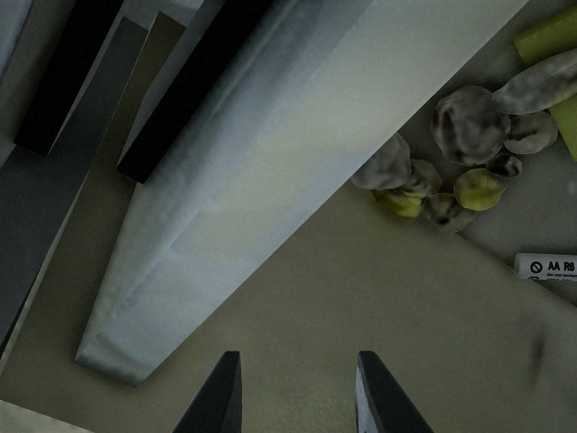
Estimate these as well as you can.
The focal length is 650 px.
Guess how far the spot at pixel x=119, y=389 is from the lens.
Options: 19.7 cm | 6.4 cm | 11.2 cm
19.7 cm

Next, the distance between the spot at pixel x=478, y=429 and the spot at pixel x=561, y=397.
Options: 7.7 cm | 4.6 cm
7.7 cm

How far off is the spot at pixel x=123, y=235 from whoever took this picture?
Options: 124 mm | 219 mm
219 mm

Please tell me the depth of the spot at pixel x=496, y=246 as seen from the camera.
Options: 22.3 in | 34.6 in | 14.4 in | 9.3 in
14.4 in

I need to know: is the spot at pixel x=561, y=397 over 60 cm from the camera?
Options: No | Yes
No

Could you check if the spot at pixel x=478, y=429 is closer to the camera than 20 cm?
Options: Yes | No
No

